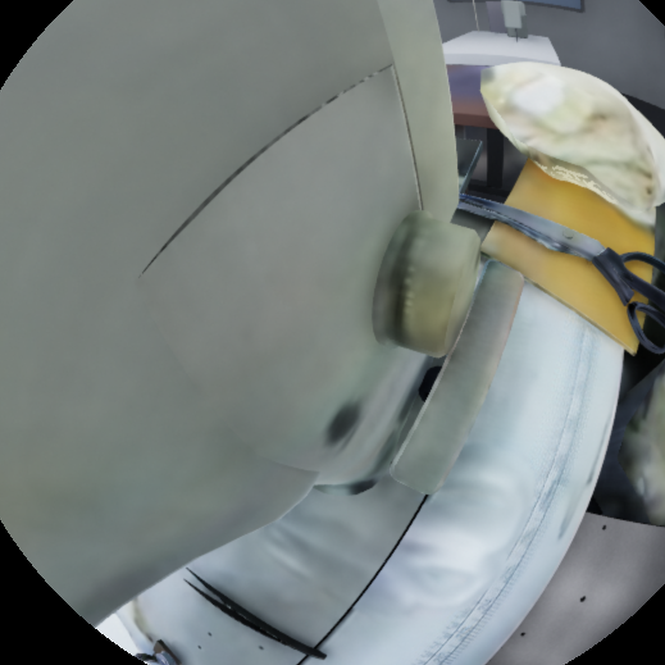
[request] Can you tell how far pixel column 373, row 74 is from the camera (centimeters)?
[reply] 4.4 cm
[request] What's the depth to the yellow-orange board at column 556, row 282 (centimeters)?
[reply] 17.0 cm
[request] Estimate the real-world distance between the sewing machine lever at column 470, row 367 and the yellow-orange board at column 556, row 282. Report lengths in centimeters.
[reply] 13.9 cm
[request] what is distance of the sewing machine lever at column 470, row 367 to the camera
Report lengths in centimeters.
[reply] 10.9 cm
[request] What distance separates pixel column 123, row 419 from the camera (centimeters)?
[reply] 3.4 cm
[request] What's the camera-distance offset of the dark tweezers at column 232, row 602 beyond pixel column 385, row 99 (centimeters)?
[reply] 9.2 cm
